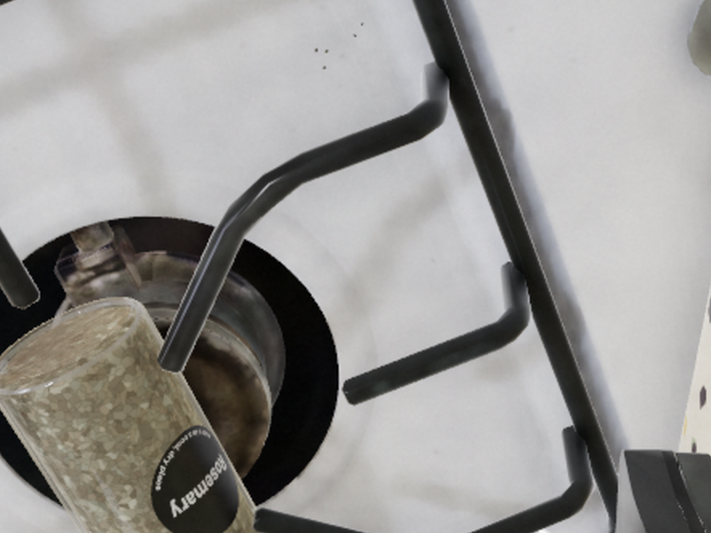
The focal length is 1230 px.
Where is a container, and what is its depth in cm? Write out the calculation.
Pixel: (164, 477)
Edges: (71, 518), (211, 427)
Size in pixels = √((211 - 71)² + (518 - 427)²) = 167 px
Actual size ≈ 4.1 cm
Depth = focal length × actual size / size in pixels = 1230 × 4.1 / 167 = 30.2 cm
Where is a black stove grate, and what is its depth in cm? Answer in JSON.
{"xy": [589, 458], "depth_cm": 35.7}
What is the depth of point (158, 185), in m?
0.325
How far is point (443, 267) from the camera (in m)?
0.349
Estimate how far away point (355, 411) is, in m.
0.365
